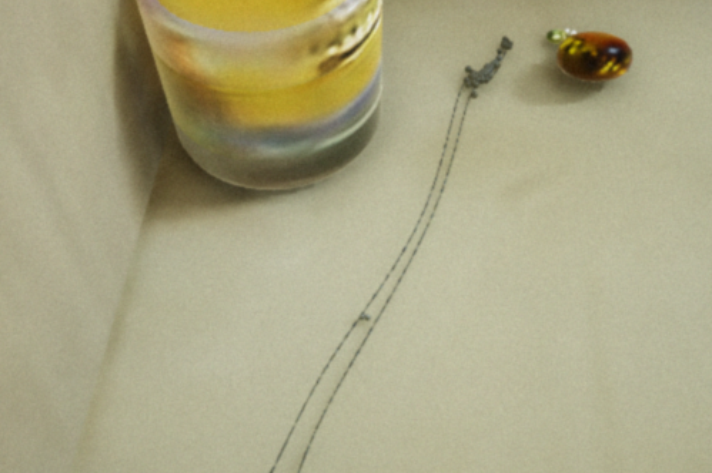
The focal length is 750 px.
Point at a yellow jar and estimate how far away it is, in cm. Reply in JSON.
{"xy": [314, 127], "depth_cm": 20.0}
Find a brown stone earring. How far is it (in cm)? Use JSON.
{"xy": [607, 60], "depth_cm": 23.4}
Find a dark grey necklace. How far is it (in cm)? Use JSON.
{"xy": [473, 76], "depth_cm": 24.5}
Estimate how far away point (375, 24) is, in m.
0.198
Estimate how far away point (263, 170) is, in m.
0.208
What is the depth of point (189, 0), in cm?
18.3
